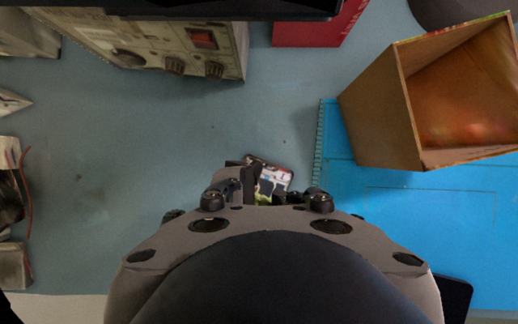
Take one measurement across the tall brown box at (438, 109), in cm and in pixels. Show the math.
Physical size ≈ 11.4 cm
Endpoints: (417, 35), (454, 165)
Size in the image = √((454 − 417)² + (165 − 35)²) = 135 px
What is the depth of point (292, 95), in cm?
29.1
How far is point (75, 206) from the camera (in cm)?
29.8
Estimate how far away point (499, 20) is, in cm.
16.5
